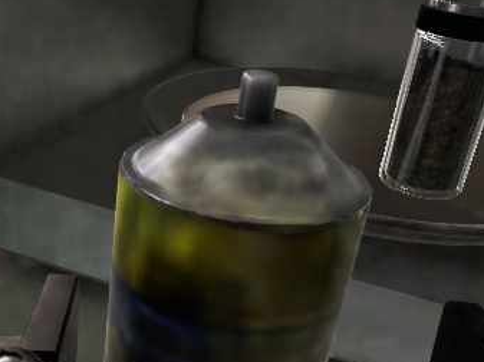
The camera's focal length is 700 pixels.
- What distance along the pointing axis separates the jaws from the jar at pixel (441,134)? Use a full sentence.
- Ignoring sideways offset, the jar at pixel (441,134) is ahead of the fingertips along the gripper's pointing direction by 18.1 centimetres.
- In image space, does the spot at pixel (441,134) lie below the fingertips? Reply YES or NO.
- NO.
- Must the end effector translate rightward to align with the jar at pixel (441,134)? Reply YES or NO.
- YES.
